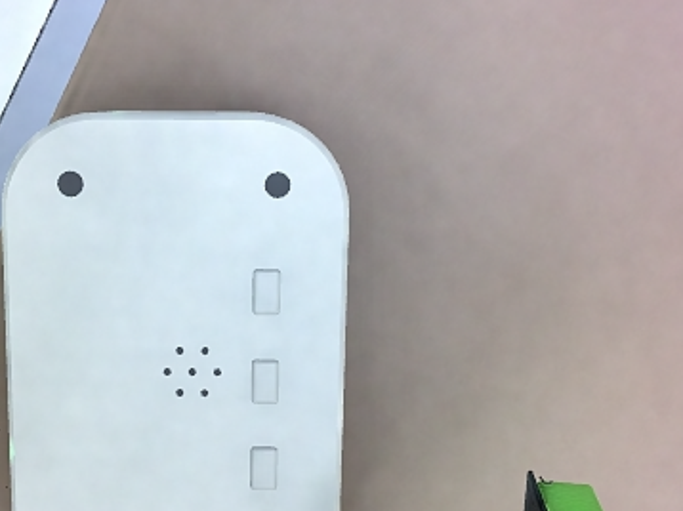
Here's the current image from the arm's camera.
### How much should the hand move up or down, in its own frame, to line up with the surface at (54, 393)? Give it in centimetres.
Down: 2 cm

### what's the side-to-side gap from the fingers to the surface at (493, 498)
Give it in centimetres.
Right: 7 cm

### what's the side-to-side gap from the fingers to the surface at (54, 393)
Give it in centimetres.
Left: 4 cm

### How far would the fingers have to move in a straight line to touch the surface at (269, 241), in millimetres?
72 mm

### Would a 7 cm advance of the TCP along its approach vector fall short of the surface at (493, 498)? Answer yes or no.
Yes

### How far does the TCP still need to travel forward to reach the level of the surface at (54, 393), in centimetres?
6 cm

